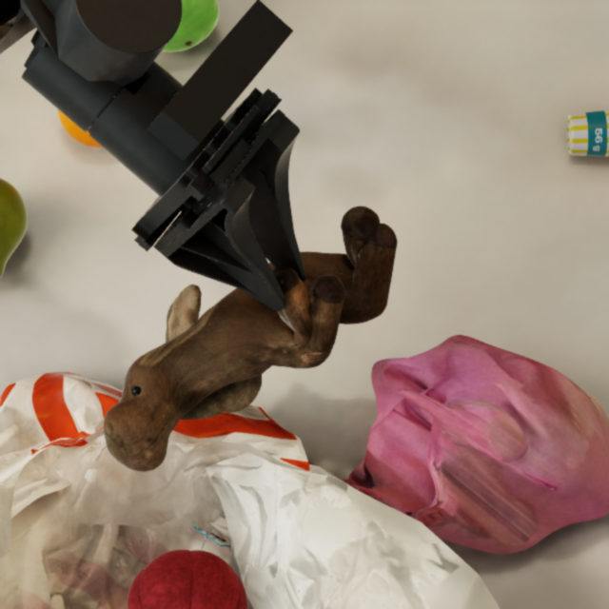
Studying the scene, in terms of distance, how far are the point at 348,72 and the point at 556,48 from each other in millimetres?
189

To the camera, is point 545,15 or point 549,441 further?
point 545,15

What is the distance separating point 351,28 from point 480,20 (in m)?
0.12

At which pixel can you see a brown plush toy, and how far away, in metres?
[214,350], 0.914 metres

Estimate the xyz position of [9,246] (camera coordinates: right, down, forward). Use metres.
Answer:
(-0.226, -0.044, 1.124)

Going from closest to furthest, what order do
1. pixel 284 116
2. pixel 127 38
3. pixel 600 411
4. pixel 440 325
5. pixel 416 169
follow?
pixel 127 38
pixel 284 116
pixel 600 411
pixel 440 325
pixel 416 169

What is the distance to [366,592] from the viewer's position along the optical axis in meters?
0.91

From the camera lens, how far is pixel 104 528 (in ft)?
3.32

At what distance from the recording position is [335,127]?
4.099 feet

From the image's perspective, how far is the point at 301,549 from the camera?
37.81 inches

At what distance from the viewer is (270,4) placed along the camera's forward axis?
52.22 inches

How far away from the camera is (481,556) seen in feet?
3.40

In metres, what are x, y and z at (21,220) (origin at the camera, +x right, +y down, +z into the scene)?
(-0.217, -0.065, 1.130)

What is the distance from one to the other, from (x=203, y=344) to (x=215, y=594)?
6.35 inches

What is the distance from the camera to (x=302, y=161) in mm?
1228

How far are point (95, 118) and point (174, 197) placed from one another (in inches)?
2.47

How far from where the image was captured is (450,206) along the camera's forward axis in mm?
1208

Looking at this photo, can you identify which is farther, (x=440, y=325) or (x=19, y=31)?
(x=440, y=325)
